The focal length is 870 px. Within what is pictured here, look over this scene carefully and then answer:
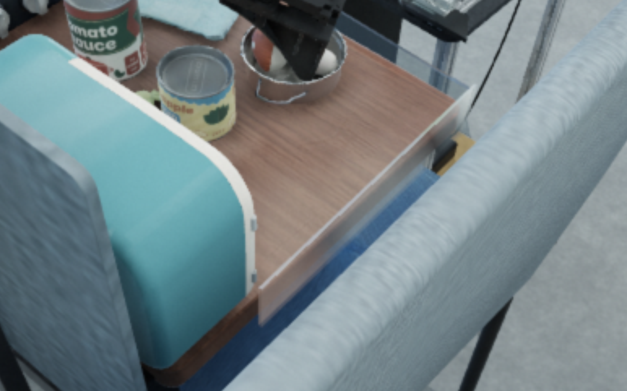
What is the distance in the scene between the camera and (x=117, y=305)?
20.02 inches

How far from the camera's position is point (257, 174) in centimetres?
76.3

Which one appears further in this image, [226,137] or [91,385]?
[226,137]

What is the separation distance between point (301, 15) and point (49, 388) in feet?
1.63

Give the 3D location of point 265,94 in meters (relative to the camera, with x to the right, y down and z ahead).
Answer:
(-0.044, -0.092, 0.817)

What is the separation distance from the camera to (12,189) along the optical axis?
49.8 cm

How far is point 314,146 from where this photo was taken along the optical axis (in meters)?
0.79

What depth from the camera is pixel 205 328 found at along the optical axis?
24.51 inches

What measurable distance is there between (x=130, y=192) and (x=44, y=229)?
0.06m

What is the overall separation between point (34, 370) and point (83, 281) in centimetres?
48.9

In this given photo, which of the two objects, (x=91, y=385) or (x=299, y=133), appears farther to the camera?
(x=299, y=133)

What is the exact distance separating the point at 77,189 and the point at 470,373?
882 millimetres

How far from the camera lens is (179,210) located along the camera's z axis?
54.0 centimetres

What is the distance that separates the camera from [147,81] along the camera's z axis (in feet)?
2.73

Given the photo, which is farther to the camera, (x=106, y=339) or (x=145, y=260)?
(x=106, y=339)

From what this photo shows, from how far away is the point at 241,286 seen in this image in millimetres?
633

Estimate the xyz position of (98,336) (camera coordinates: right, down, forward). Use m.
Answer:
(-0.141, 0.093, 0.566)
